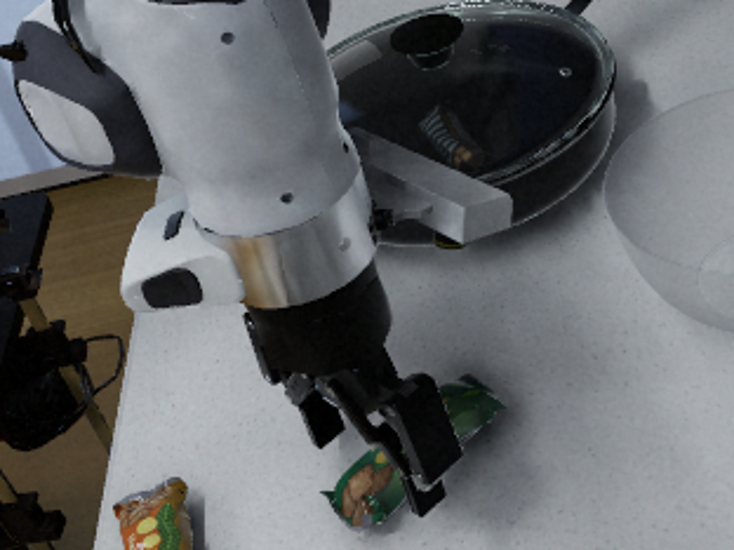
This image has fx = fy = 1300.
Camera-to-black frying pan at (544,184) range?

93.7 centimetres

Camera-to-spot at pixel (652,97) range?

105.2 centimetres

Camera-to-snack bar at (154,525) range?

79.8 centimetres

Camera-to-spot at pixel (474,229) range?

68.1 centimetres

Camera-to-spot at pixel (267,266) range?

63.9 centimetres

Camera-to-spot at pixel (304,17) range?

59.2 centimetres

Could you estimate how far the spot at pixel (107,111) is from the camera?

61.6 centimetres

